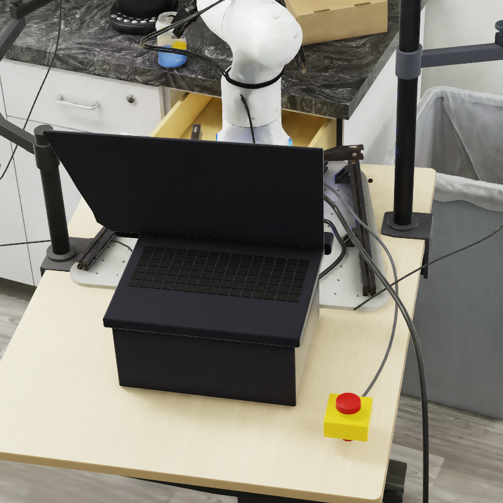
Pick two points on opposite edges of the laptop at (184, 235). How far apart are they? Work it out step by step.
Real size ≈ 32.3 cm
Opposite edges: (178, 335), (191, 139)
Size in pixels = sqrt((191 - 178)^2 + (335 - 139)^2) = 196 px
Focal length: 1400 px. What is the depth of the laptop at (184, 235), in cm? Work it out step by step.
Depth = focal length * real size / size in pixels = 1400 * 32.3 / 196 = 230.7 cm
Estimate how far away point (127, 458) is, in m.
2.212
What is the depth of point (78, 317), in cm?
250.3
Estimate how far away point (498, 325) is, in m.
3.242
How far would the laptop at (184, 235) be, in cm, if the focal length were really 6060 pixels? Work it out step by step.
Depth = focal length * real size / size in pixels = 6060 * 32.3 / 196 = 998.7 cm
